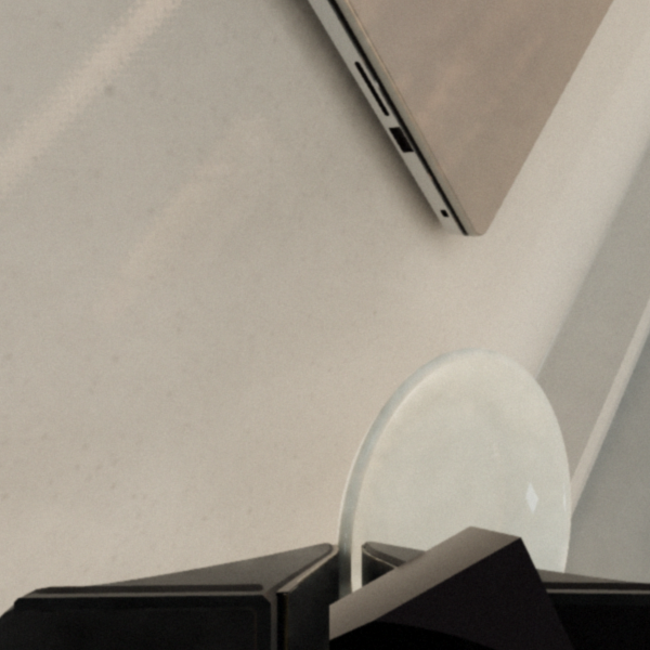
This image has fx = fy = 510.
- Distance of the surface at (256, 597) from the lens? (in cm) Tell me briefly.
- I'd say 5.0 centimetres.
- Distance of the surface at (350, 63) from the lens? (in cm) Tell me briefly.
- I'd say 18.4 centimetres.
- Distance of the surface at (213, 498) from the lens? (in cm) Tell me briefly.
- I'd say 19.5 centimetres.
- Distance of the surface at (95, 89) from the lens? (in cm) Tell me briefly.
- I'd say 14.0 centimetres.
- Distance of the surface at (44, 485) from the lens? (in cm) Tell me briefly.
- I'd say 15.3 centimetres.
- Distance of the surface at (206, 558) from the lens? (in cm) Tell me briefly.
- I'd say 19.8 centimetres.
